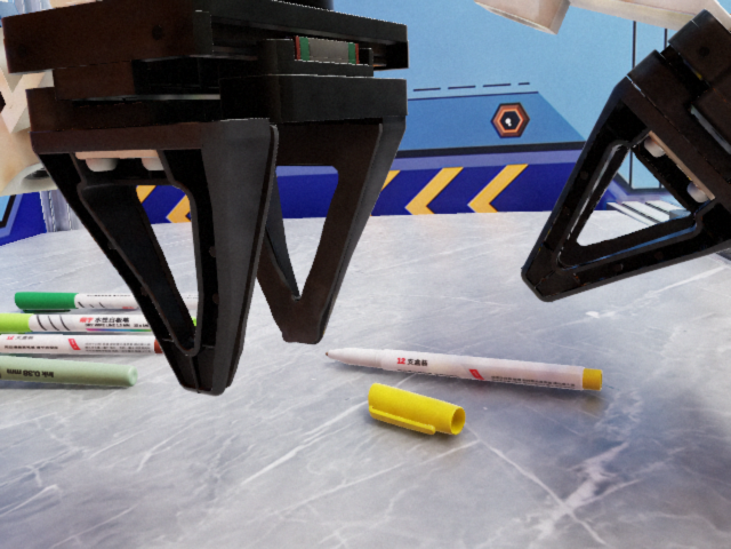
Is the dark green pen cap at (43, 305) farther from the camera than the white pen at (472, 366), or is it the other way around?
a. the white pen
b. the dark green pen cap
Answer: b
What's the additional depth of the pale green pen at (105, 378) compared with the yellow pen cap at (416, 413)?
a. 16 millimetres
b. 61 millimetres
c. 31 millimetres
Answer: b
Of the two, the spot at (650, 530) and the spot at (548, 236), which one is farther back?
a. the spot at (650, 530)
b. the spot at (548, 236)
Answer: b
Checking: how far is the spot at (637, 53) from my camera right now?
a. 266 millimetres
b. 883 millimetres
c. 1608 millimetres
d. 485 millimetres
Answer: b
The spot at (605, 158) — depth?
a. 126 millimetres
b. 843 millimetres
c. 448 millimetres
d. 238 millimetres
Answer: d
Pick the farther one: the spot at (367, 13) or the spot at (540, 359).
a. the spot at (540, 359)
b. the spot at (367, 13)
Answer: b
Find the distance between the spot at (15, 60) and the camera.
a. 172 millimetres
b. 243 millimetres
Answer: a
